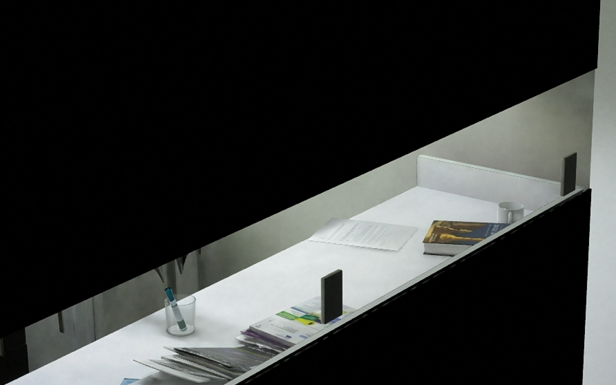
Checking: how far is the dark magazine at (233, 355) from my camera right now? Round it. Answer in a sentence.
It's 4.2 m away.
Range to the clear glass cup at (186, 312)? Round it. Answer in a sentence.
The camera is 4.5 m from the clear glass cup at (186, 312).
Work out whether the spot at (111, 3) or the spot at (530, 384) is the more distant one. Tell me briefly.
Farther: the spot at (530, 384)
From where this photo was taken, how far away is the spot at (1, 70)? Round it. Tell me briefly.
Close to 3.2 m.
